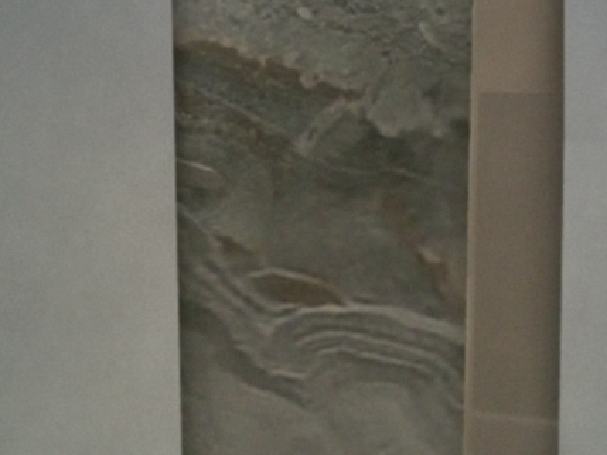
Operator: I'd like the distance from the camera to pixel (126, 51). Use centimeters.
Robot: 13.9 centimeters
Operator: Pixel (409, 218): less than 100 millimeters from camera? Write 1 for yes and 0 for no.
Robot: 0
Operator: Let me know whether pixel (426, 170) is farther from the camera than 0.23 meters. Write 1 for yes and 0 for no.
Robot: 0
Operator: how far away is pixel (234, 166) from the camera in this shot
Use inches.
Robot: 5.5 inches
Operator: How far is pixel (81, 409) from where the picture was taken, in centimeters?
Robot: 13.5 centimeters
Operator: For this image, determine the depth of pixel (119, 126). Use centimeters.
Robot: 13.8 centimeters
